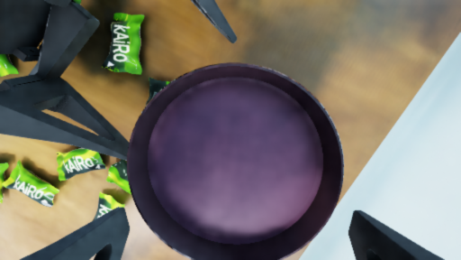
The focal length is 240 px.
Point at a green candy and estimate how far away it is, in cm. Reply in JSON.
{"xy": [121, 49], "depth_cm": 18.2}
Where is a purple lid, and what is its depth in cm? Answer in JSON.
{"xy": [243, 147], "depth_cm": 11.2}
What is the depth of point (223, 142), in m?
0.11
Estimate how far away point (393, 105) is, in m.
0.19
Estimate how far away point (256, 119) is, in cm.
11.0
